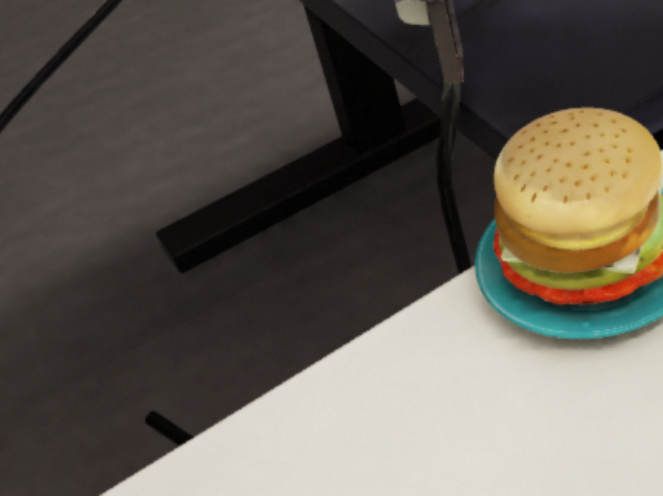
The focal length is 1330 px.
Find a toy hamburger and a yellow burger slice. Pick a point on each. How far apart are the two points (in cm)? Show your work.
Toy hamburger: at (606, 147), depth ≈ 52.7 cm
Yellow burger slice: at (577, 243), depth ≈ 51.8 cm
Gap in the image plane ≈ 3.9 cm
Depth gap = 52.7 - 51.8 = 0.9 cm
Distance = √(gap in the image plane² + depth gap²) = √(3.9² + 0.9²) = 4.0 cm
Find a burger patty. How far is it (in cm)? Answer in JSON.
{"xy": [527, 254], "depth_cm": 53.0}
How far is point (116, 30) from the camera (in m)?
2.303
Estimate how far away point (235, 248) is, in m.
1.807
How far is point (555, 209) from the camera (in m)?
0.516
